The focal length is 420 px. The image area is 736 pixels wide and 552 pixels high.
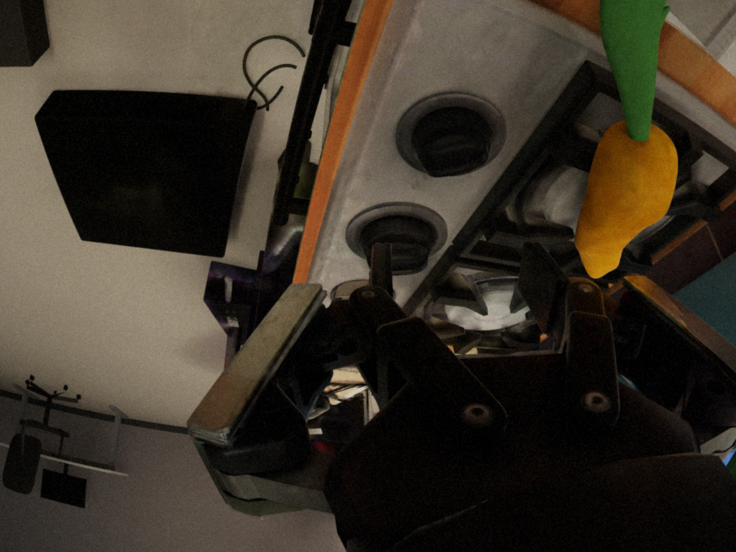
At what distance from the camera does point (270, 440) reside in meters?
0.07

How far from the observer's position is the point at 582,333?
0.09m

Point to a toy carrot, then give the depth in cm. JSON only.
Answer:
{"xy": [621, 188], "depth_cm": 13.2}

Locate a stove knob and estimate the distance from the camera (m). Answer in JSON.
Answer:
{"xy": [467, 130], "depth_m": 0.162}

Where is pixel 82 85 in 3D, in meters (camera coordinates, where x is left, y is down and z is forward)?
(0.640, -0.427, 0.720)

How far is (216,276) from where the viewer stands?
4.378 feet

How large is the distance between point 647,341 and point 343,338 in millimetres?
99

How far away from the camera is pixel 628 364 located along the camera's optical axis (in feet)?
0.39

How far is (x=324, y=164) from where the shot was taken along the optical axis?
0.21 meters

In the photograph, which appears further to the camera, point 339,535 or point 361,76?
point 361,76

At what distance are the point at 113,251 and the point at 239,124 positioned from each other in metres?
0.86

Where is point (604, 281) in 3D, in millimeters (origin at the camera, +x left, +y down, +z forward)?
(-171, 3, 270)

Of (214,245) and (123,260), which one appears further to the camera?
(123,260)

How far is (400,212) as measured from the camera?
0.733 feet

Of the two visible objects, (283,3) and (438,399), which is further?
(283,3)

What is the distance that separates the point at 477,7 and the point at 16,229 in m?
1.66

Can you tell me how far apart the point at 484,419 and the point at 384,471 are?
0.068ft

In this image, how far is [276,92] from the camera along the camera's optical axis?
2.626ft

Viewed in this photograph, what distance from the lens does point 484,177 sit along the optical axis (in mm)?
202
